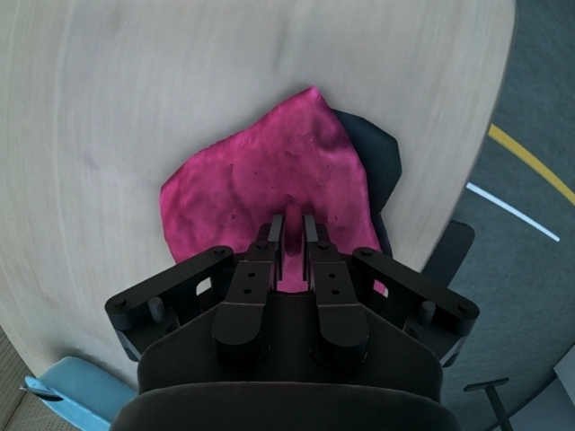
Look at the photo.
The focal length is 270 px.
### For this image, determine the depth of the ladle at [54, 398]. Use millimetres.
227 millimetres.

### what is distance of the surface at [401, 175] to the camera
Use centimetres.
17.2 centimetres.

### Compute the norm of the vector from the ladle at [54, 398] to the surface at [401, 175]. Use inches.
20.3 inches.

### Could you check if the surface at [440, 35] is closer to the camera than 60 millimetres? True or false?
False.

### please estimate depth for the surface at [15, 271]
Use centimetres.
24.8 centimetres.

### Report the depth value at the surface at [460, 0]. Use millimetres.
117 millimetres.

